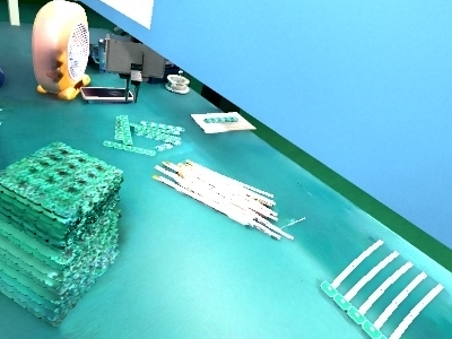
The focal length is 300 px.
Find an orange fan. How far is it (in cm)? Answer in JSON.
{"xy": [51, 46], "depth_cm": 86.2}
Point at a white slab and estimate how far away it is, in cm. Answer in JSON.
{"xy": [198, 118], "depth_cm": 108.6}
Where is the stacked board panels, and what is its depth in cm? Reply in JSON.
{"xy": [48, 185], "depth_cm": 51.4}
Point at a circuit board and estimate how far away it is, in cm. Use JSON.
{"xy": [370, 328], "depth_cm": 52.8}
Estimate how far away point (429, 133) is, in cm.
24.2
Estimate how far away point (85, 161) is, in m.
0.591
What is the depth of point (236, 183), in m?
0.812
